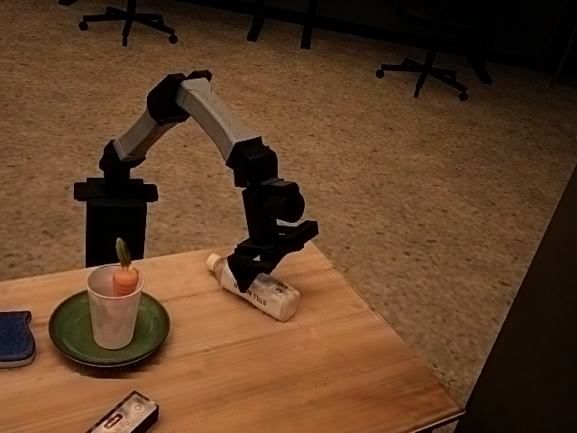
### Out of the spot at pixel column 13, row 351 and the spot at pixel column 141, row 152, which is closer in?
the spot at pixel column 13, row 351

### In this picture, how far from the camera is the spot at pixel column 288, row 327?
47.6 in

### Give me the depth of the spot at pixel column 263, row 170.
44.8 in

### distance from camera to the spot at pixel column 404, row 347?
48.0 in

### From this vantage point, how far off is the orange carrot at column 123, row 274?
40.4 in

### does the translucent plastic cup at column 106, row 308 exceed 98 in in distance from the camera
Answer yes or no.
no

### Range to the spot at pixel column 175, row 313?
46.7 in

### Quick check: how far is the spot at pixel column 288, row 327 from the orange carrot at column 123, row 274?
13.8 in

